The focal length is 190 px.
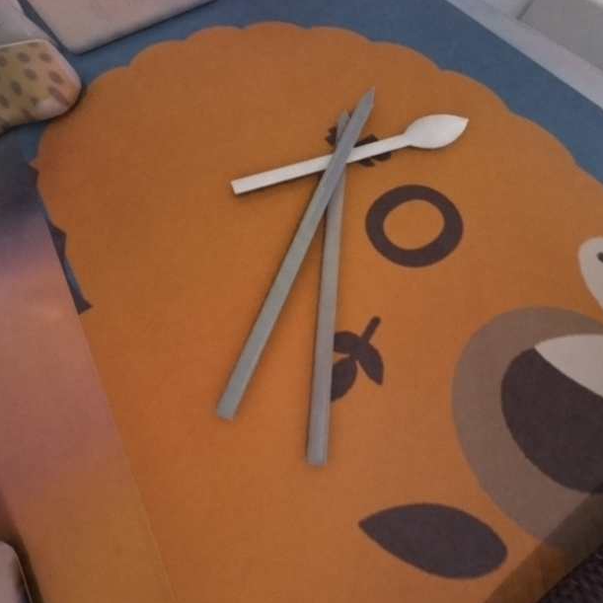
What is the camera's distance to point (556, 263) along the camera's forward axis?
0.337ft

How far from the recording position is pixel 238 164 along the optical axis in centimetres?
11.5

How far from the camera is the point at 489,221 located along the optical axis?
108 mm

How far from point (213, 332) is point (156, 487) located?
6.7 centimetres

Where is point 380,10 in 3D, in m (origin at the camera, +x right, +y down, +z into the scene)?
(0.063, -0.237, 0.149)

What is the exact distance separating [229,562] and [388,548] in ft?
0.204

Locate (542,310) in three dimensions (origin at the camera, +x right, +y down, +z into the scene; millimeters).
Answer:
(119, 4, 97)

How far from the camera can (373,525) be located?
77 millimetres

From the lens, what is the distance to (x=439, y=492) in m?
0.080

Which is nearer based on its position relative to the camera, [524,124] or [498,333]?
[498,333]

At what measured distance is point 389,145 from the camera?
0.113 m

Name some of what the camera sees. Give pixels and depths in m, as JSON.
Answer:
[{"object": "white spoon", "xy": [426, 132], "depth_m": 0.114}, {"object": "grey utensil", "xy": [236, 377], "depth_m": 0.084}]

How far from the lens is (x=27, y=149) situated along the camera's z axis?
116mm

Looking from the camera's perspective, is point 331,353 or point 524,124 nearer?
point 331,353

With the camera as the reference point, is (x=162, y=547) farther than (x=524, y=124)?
No

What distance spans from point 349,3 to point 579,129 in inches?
7.74

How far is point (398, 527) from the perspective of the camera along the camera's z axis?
0.254 feet

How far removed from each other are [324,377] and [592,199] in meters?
0.183
